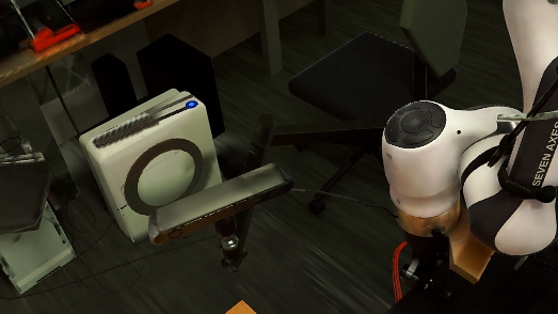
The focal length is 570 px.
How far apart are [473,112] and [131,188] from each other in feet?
4.791

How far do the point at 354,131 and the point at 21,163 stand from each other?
1.388 m

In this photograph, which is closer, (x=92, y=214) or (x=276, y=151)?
(x=92, y=214)

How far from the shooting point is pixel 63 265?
2.039 m

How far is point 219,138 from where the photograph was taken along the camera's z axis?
2485mm

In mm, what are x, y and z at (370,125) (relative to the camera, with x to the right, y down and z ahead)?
(146, -50, 901)

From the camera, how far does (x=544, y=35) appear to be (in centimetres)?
48.2

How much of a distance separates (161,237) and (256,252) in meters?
1.420

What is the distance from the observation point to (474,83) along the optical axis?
2607mm

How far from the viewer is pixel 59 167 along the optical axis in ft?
7.099

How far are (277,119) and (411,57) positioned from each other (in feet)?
2.445

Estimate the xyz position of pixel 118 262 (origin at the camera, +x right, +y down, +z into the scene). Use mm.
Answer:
(-575, 378, 2035)

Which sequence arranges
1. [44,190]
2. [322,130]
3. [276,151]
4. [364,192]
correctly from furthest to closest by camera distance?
[276,151], [364,192], [44,190], [322,130]

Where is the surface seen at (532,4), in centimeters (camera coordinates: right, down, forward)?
(21.6, -12.9, 48.2)

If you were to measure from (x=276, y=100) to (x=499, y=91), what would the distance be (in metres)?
1.006

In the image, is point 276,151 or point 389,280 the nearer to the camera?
point 389,280

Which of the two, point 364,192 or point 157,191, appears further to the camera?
point 364,192

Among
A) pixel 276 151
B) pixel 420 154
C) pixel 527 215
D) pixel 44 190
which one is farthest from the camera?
pixel 276 151

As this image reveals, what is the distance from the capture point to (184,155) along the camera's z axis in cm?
200.0

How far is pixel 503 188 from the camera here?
0.561m

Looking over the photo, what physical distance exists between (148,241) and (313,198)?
63.7cm

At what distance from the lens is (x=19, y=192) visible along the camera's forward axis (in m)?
1.781

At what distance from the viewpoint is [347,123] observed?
2.985ft
